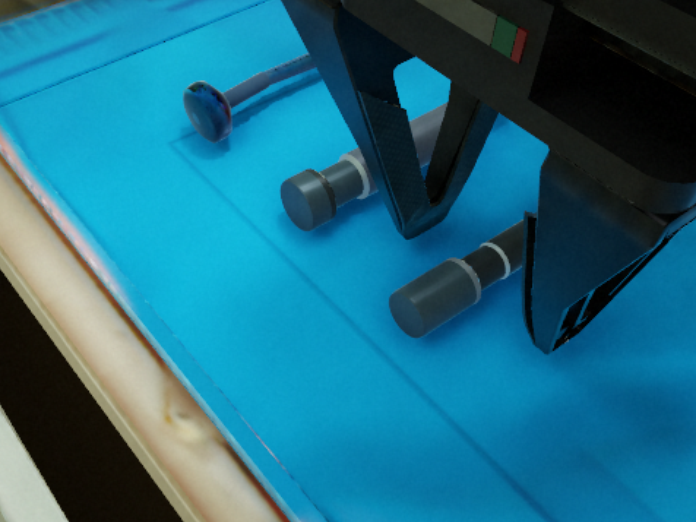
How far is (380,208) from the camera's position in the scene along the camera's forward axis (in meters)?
0.219

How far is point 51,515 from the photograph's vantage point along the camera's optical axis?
0.186 m

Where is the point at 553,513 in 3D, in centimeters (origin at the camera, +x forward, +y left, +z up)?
(16.2, -4.2, -5.3)

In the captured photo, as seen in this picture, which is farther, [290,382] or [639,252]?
[290,382]

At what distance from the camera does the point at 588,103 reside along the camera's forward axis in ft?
0.373

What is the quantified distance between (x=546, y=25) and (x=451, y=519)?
0.101m

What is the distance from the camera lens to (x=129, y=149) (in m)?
0.231

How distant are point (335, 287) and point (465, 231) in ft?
0.135

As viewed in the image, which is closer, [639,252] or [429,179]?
[639,252]

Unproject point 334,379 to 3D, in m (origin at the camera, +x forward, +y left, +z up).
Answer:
(0.180, 0.003, -0.028)

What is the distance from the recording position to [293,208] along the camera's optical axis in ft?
0.684

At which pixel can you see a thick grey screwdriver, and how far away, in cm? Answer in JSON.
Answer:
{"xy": [318, 206], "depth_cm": 20.2}

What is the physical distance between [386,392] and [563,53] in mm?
92

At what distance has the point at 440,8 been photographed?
0.388ft

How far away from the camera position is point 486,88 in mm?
119

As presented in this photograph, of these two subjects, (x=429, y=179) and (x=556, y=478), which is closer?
(x=556, y=478)

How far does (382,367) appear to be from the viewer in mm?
183

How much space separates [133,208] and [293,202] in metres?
0.047
